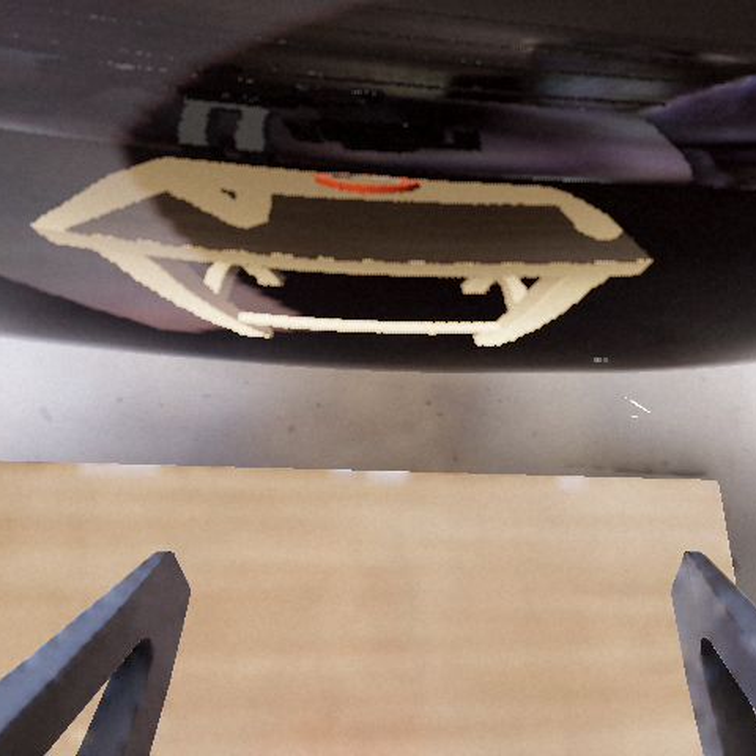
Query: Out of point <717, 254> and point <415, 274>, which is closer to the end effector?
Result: point <415, 274>
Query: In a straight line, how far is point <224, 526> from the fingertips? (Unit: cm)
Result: 19.6 cm
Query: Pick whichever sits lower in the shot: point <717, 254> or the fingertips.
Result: the fingertips
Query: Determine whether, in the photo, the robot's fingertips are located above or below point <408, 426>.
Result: below
